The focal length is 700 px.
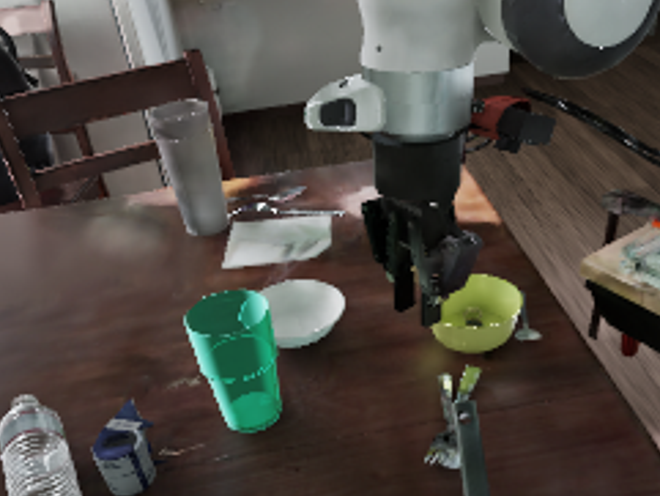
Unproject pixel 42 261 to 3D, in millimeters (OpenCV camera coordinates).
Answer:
(-468, 35, 1202)

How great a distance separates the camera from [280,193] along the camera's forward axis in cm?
130.6

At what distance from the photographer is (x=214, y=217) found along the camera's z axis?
119.6 cm

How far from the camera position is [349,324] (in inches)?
36.45

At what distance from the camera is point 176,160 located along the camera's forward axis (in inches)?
44.83

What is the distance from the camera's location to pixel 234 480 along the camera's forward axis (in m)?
0.704

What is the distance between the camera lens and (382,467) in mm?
692

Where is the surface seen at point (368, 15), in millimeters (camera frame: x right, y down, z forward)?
(31, -162, 545)

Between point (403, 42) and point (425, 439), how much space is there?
1.302 ft

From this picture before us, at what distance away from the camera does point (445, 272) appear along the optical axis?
1.944 ft

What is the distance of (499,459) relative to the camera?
26.78 inches
